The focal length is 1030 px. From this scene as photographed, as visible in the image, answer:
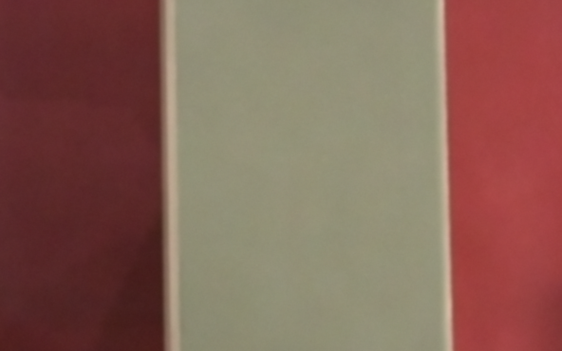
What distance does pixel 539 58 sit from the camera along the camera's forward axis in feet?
1.114

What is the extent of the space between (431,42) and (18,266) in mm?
199

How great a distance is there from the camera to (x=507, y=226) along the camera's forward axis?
329 millimetres

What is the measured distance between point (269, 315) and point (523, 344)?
271mm

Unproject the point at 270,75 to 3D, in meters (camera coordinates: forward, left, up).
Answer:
(0.075, 0.001, 0.007)

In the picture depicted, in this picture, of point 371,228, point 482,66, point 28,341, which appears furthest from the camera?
point 482,66

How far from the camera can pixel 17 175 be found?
0.843 ft

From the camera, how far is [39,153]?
260mm

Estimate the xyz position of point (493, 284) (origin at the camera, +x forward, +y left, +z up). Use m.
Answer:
(0.325, -0.067, -0.034)

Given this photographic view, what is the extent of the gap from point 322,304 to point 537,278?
0.898 feet

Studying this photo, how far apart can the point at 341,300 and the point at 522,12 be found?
0.923 ft

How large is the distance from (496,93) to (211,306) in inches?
10.61

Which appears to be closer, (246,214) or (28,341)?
(246,214)

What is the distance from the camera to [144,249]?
0.890 ft

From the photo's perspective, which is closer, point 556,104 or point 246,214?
point 246,214

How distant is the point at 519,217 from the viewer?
0.332 m

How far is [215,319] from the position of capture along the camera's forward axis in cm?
7.3

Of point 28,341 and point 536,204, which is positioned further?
point 536,204

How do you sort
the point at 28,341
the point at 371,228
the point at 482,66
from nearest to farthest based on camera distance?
the point at 371,228 → the point at 28,341 → the point at 482,66

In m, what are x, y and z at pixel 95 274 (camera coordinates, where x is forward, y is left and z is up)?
(0.264, 0.048, -0.026)

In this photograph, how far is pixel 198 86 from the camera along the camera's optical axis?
75 mm

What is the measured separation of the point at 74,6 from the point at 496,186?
0.144m

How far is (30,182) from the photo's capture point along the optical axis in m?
0.258
